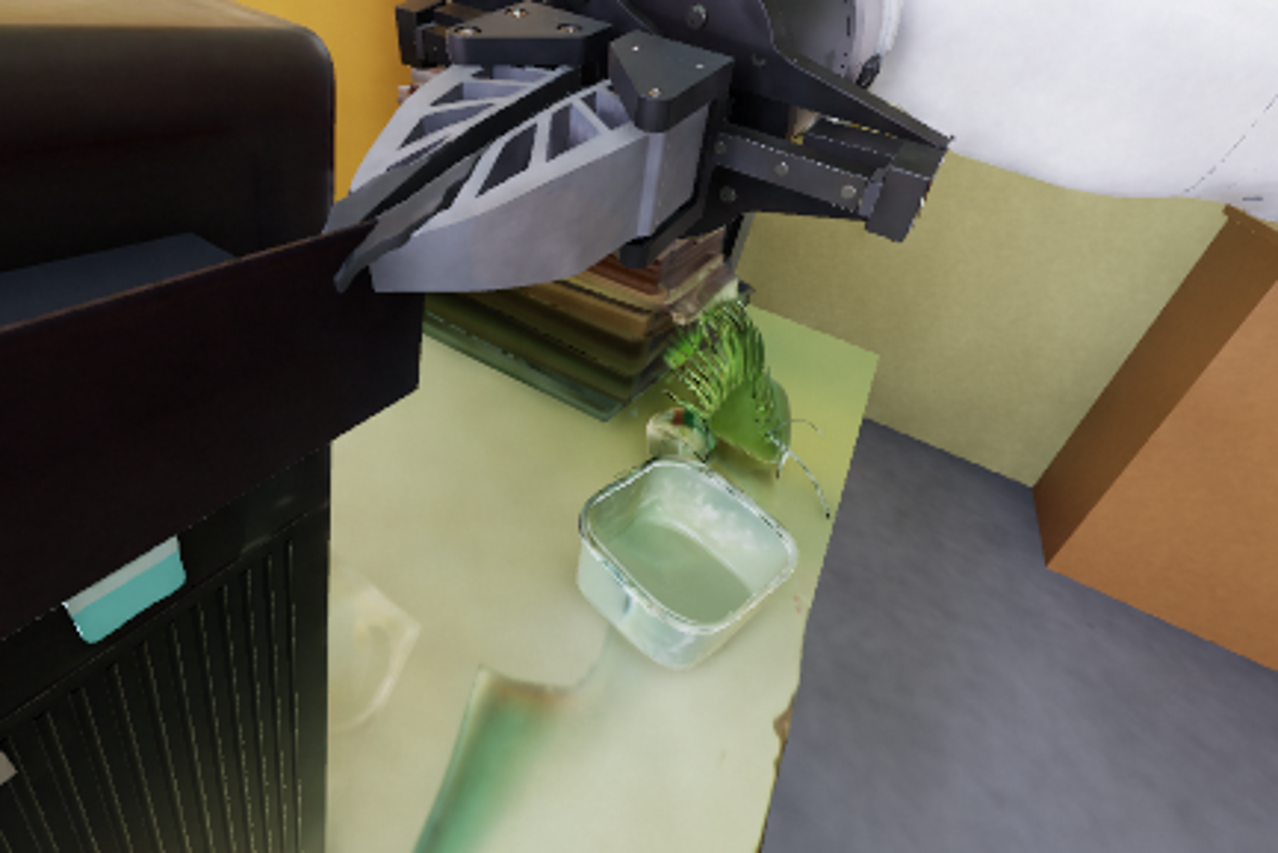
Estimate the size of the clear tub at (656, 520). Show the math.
Real size ≈ 13.7 cm
Opposite edges: (608, 485), (745, 622)
Apparent size = sqrt((745 - 608)^2 + (622 - 485)^2) = 194 px
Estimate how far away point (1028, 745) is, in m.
1.346
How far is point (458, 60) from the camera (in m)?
0.142
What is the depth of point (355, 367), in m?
0.117
